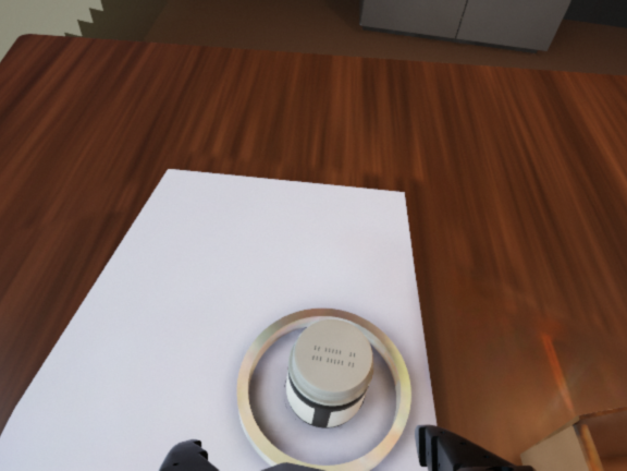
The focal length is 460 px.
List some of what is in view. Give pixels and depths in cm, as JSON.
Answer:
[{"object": "cream ring", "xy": [251, 430], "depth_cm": 22.6}, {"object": "lidded jar", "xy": [330, 413], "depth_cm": 22.0}]

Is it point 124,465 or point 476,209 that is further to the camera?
point 476,209

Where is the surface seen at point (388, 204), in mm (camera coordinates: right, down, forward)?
(57, -24, 350)

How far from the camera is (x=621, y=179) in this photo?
39.7cm

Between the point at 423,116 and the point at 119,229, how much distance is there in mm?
284

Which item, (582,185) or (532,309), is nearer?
(532,309)

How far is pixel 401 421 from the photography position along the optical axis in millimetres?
232

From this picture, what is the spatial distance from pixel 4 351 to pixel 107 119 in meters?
0.206

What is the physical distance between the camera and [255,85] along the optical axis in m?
0.443

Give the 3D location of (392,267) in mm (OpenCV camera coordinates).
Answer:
(54, 22, 311)

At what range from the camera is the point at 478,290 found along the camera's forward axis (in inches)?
12.03

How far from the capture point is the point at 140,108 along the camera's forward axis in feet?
1.331

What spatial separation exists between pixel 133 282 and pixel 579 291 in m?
0.296

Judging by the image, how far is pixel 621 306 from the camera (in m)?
0.305

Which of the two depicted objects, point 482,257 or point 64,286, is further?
point 482,257

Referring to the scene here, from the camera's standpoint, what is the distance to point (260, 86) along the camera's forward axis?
0.443 m

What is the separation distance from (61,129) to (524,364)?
1.244ft

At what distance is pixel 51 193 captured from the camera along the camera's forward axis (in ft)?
1.098
